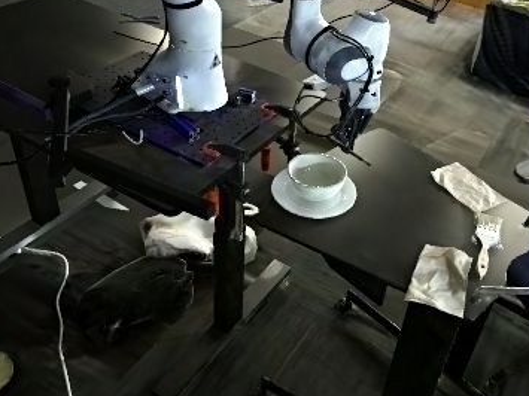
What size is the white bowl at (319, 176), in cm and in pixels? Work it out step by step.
True size ~ 12.9 cm
Edges: (287, 177), (347, 177)
Size in the image = 347 - 287 = 60 px
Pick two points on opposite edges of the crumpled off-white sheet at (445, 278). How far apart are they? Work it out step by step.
True size ~ 10.4 cm
Edges: (414, 269), (467, 285)
Size in the image = sqrt((467 - 414)**2 + (285 - 269)**2) = 55 px
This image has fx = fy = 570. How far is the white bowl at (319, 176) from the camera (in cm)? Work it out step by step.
Distance from the camera = focal length * true size / size in the image = 570 * 12.9 / 60 = 122.5 cm
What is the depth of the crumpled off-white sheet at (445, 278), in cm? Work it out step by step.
Distance from the camera = focal length * true size / size in the image = 570 * 10.4 / 55 = 107.8 cm
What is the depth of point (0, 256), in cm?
186.1
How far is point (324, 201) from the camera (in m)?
1.26
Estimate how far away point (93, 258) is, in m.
2.00
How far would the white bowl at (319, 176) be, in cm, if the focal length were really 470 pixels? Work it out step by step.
Distance from the camera = focal length * true size / size in the image = 470 * 12.9 / 60 = 101.0 cm
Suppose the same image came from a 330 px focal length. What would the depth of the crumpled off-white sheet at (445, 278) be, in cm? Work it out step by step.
Distance from the camera = focal length * true size / size in the image = 330 * 10.4 / 55 = 62.4 cm
